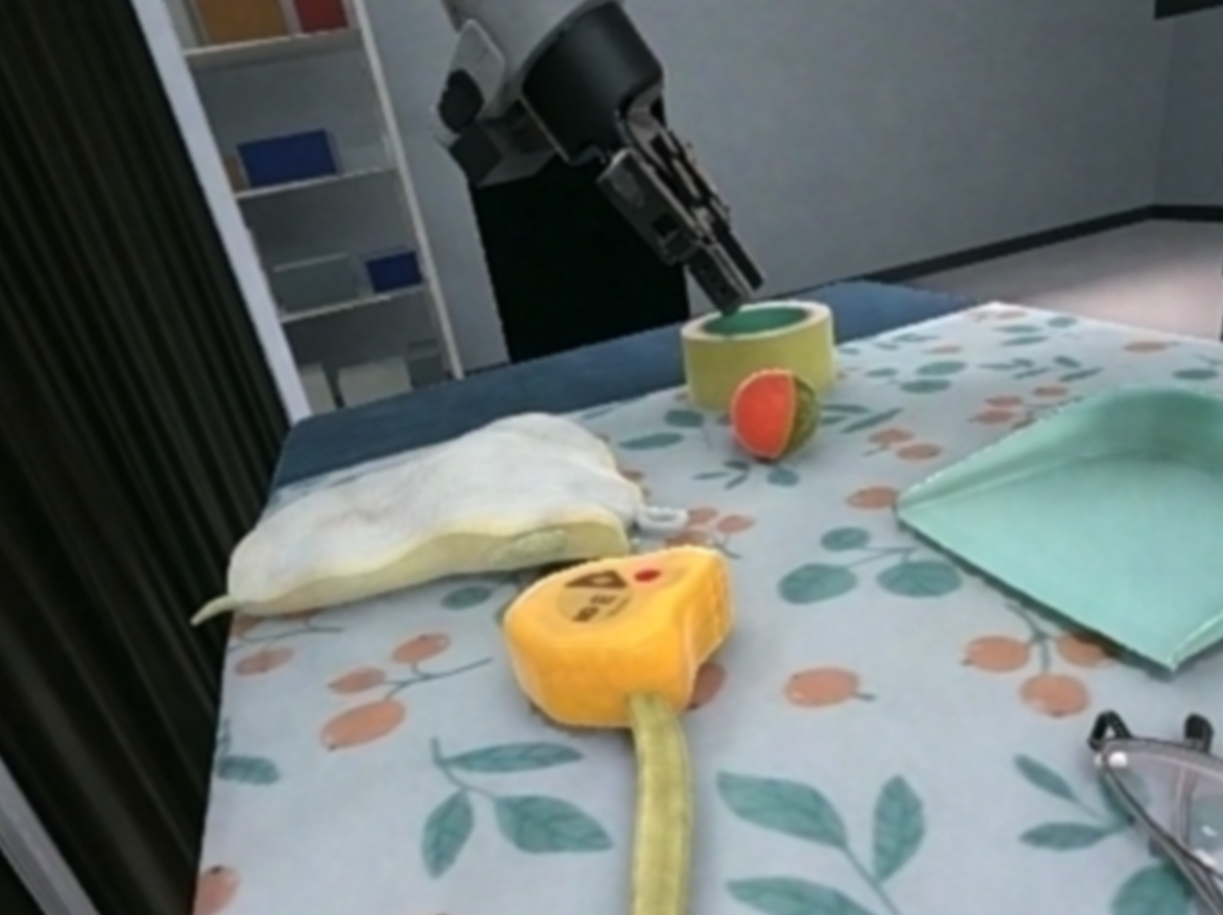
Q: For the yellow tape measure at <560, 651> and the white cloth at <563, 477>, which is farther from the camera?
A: white cloth
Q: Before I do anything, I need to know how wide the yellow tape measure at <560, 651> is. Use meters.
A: 0.081
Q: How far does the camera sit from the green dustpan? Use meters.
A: 0.327
